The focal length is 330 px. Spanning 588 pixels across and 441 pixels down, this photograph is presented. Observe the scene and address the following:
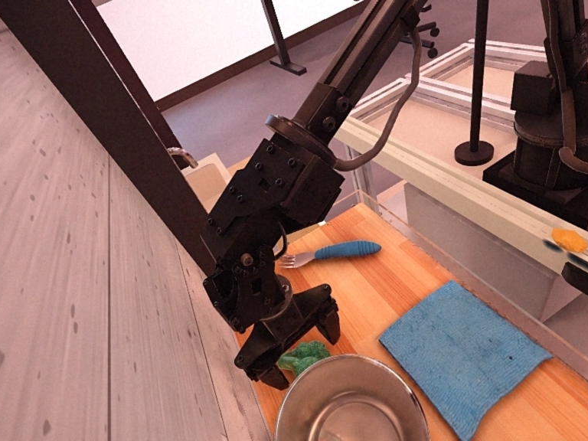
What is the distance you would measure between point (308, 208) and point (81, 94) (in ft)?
0.77

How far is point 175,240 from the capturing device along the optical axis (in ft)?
1.24

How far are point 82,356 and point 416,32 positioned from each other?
0.24 metres

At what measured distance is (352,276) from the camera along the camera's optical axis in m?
0.41

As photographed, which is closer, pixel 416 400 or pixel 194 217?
pixel 416 400

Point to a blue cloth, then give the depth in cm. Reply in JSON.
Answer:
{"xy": [452, 340], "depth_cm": 31.5}

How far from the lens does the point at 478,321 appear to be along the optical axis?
1.052 ft

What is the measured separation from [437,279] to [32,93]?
0.40 metres

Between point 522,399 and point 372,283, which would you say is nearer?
point 522,399

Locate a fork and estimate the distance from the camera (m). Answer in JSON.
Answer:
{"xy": [332, 249], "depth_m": 0.433}

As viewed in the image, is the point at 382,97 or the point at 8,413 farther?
the point at 382,97

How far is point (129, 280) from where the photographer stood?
199mm

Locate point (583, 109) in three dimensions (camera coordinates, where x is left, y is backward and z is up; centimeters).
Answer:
(-29.9, -34.0, 11.4)

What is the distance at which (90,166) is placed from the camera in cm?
24.5

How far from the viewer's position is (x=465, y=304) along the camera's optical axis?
0.34 meters

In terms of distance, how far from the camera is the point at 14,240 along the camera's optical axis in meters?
0.12

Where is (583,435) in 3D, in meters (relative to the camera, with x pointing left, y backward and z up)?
(-0.217, -0.246, -0.161)

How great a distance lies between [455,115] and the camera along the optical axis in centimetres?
67.0

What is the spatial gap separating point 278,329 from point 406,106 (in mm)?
661
